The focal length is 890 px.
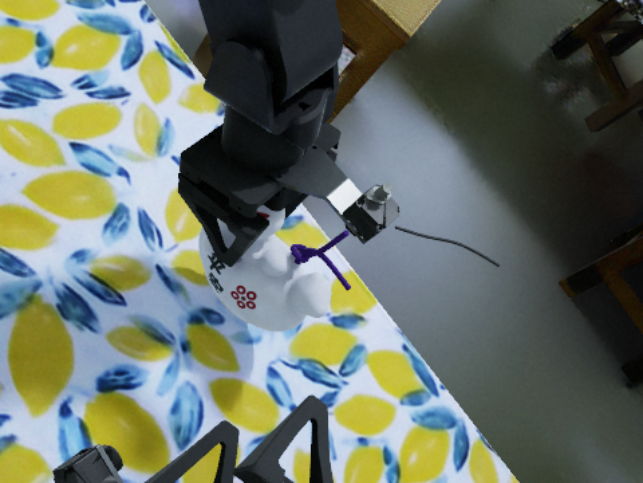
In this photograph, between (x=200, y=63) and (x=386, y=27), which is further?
(x=200, y=63)

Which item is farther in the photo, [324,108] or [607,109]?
[607,109]

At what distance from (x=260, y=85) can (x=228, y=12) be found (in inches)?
1.78

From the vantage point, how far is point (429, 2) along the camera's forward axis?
1526mm

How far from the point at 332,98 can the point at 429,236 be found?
4.360 feet

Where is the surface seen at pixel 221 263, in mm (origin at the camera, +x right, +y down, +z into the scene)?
(-75, 17, 673)

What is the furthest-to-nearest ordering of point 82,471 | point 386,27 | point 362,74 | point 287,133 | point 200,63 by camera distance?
point 200,63 > point 362,74 > point 386,27 > point 287,133 > point 82,471

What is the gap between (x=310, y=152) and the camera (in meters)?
0.604

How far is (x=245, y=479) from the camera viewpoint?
49.8 centimetres

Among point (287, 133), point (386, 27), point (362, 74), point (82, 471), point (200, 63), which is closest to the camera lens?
point (82, 471)

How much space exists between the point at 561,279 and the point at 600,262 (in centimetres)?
12.5

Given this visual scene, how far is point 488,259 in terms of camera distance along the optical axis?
1.953 m

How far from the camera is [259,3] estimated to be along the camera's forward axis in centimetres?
49.7

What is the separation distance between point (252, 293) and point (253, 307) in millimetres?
13

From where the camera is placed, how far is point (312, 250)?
2.132ft

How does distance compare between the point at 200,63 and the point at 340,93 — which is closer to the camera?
the point at 340,93

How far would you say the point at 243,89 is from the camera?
0.532 metres

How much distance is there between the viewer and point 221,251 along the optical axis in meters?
0.652

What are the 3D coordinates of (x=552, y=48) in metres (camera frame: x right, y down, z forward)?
(0.627, -0.522, 2.409)

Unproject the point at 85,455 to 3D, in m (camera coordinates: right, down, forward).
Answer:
(-0.131, 0.118, 0.495)

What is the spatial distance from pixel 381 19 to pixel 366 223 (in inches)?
37.31

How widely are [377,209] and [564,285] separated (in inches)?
61.22

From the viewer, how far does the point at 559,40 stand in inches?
93.98
